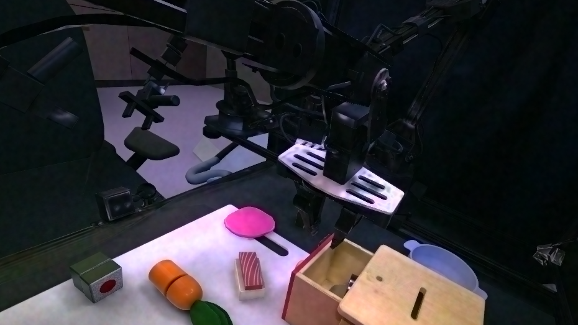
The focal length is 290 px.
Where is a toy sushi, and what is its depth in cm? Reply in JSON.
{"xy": [91, 285], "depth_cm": 34.7}
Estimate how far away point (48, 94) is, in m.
0.822
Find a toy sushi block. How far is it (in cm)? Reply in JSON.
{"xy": [246, 293], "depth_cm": 41.1}
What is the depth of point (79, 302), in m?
0.360
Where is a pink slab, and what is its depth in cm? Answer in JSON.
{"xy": [256, 218], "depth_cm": 57.7}
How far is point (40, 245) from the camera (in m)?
0.424
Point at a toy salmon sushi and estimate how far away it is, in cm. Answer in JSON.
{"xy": [247, 269], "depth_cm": 42.6}
